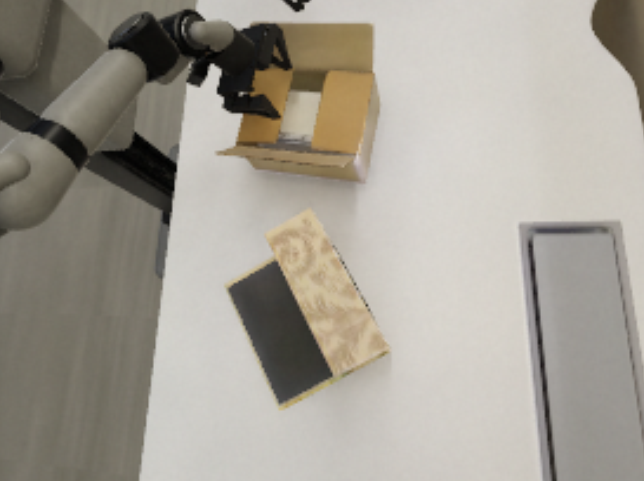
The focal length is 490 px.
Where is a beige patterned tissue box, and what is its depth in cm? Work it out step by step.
Pixel: (296, 350)
Edges: (269, 257), (336, 381)
Size in the image = √((336 - 269)² + (381 - 257)²) = 141 px
Physical size ≈ 23.3 cm
Depth = focal length × physical size / size in the image = 490 × 23.3 / 141 = 81.0 cm
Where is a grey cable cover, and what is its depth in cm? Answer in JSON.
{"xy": [576, 392], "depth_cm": 68.4}
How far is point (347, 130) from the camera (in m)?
0.770
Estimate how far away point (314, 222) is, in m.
0.740
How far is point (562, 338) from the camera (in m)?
0.708
